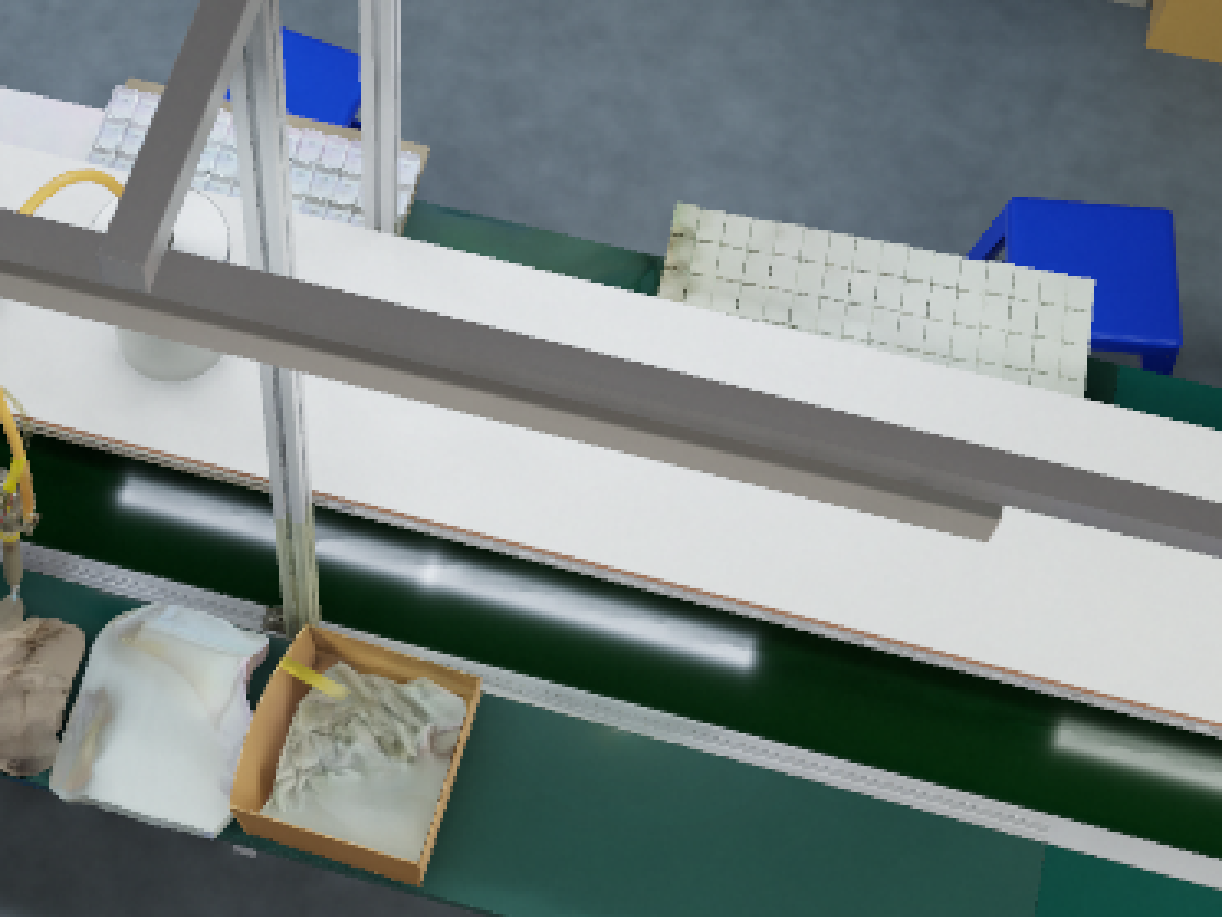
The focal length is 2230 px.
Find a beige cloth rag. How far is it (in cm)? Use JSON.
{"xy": [24, 672], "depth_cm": 312.0}
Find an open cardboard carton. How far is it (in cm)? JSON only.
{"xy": [264, 728], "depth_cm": 305.0}
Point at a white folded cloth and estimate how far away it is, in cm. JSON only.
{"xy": [185, 751], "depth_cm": 304.9}
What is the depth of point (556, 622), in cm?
319.0
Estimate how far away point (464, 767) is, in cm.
308.8
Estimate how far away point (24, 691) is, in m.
3.113
